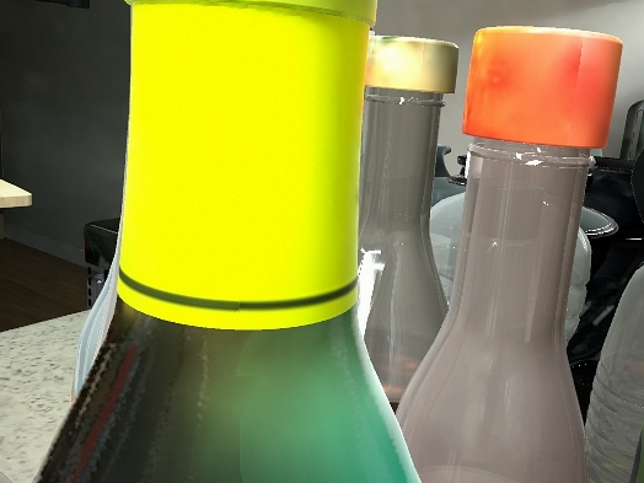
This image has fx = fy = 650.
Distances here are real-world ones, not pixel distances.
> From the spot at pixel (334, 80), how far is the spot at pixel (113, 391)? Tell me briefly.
approx 1.8 inches
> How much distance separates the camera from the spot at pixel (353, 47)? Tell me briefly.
That's 3.0 inches.
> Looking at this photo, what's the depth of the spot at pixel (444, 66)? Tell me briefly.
Around 7.0 inches.
